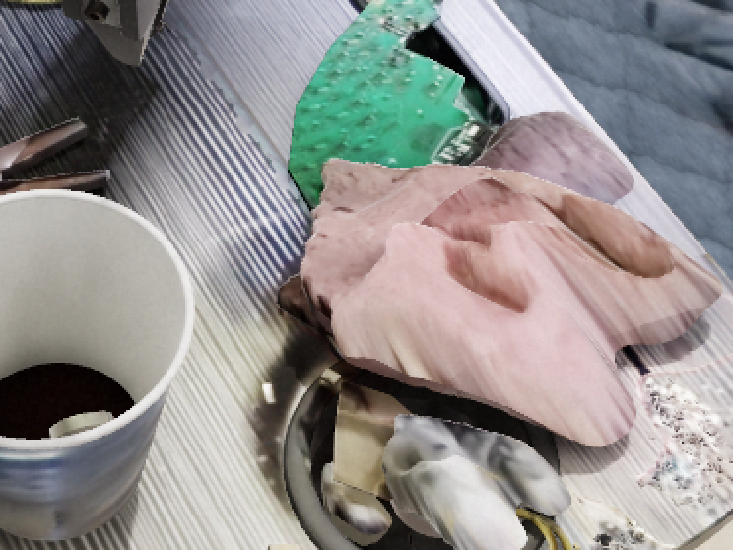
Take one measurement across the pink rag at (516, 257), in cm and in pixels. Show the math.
Real span ≈ 13.0 cm
Opposite edges: (323, 191), (695, 320)
Span in pixels = √((695 - 323)² + (320 - 191)²) = 394 px
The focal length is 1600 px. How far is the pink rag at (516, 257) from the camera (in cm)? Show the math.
Depth = focal length × real span / span in pixels = 1600 × 13.0 / 394 = 52.8 cm
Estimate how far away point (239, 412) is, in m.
0.502
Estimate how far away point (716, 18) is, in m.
0.944
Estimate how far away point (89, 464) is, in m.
0.420
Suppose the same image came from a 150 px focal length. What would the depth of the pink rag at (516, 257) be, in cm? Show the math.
Depth = focal length × real span / span in pixels = 150 × 13.0 / 394 = 4.9 cm
